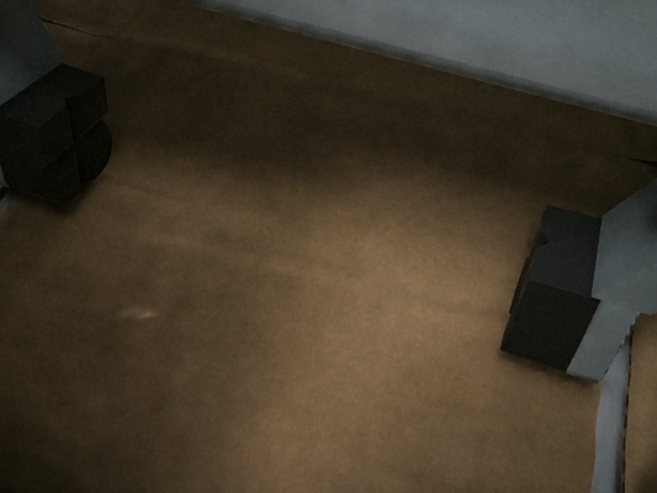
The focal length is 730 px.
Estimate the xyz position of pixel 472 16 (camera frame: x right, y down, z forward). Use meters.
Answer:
(0.013, -0.021, 0.068)

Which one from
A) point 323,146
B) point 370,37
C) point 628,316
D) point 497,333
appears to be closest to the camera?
point 370,37

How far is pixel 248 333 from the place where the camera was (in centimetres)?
11.5

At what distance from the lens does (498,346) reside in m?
0.113

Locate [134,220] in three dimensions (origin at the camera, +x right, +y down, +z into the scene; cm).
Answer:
(-3.4, -0.5, 12.7)

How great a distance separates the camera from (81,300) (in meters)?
0.118

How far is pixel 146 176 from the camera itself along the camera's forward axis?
132 millimetres

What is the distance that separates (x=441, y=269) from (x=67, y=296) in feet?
0.201

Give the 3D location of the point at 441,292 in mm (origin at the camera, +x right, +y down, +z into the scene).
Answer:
(18, 8, 119)

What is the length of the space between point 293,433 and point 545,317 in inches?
1.53

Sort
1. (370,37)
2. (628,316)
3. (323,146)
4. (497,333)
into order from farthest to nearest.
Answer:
(323,146)
(497,333)
(628,316)
(370,37)

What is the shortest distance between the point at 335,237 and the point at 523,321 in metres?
0.037

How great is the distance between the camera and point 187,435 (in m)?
0.104

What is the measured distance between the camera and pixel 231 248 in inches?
4.88

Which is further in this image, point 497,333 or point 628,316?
point 497,333

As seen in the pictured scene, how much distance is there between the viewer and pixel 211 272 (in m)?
0.121

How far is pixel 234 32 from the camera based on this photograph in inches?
5.92

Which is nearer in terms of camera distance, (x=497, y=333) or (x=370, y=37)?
(x=370, y=37)

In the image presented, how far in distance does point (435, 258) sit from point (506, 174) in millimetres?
23

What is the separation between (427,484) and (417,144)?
0.205 ft

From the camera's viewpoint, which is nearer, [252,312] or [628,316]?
[628,316]

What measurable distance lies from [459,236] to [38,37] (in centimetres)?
7.8

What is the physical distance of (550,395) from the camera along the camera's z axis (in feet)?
0.356
